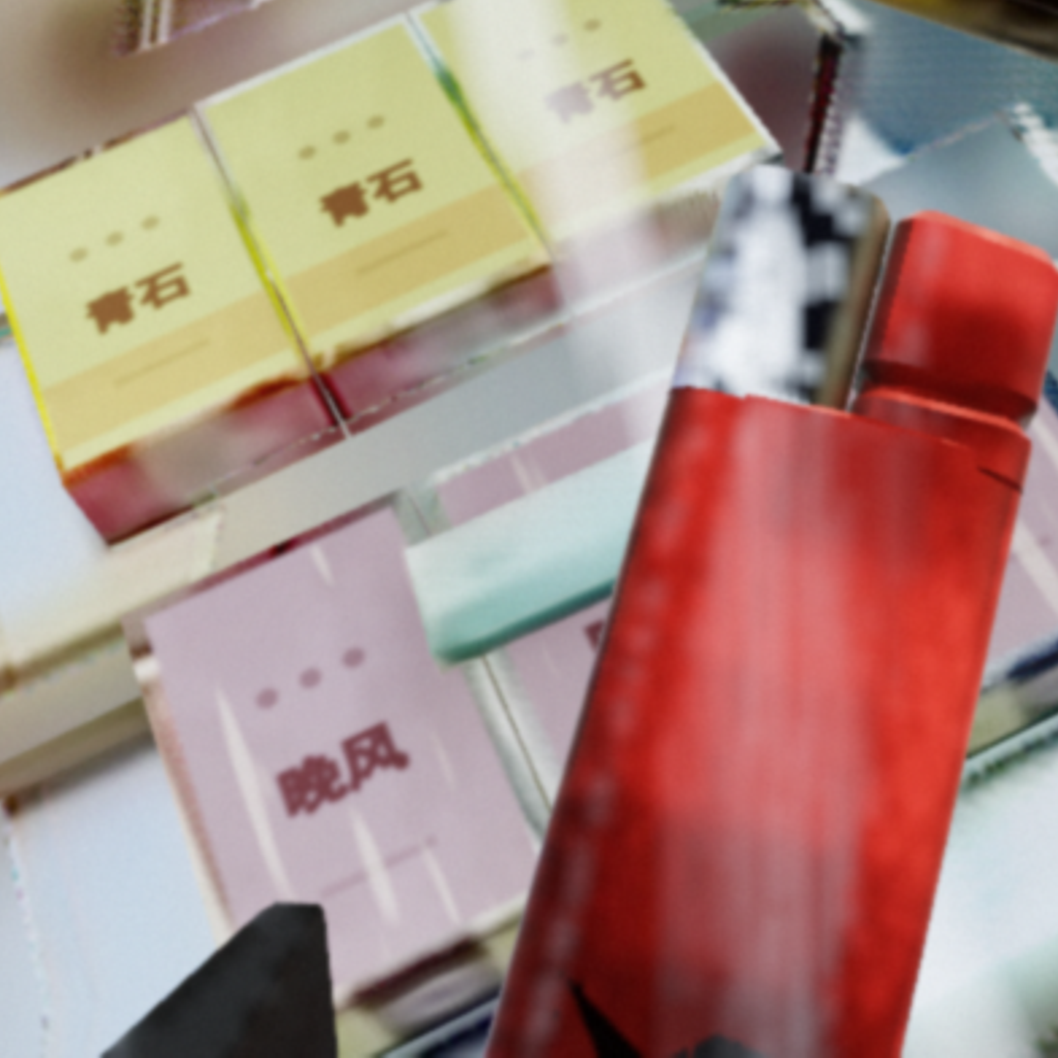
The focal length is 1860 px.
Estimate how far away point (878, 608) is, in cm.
11.1
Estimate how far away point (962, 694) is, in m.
0.111
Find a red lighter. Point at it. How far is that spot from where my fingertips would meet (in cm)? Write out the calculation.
Where the fingertips would meet: at (714, 996), depth ≈ 10.7 cm
Red lighter: at (686, 929), depth ≈ 10.5 cm
Forward = object depth - fingertip depth = 10.5 - 10.7 = -0.2 cm
Right of the fingertips ≈ -0.2 cm
Down from the fingertips ≈ -0.4 cm
Total distance = √(forward² + right² + down²) = √((-0.2)² + (-0.2)² + (-0.4)²) = 0.5 cm
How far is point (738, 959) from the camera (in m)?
0.105
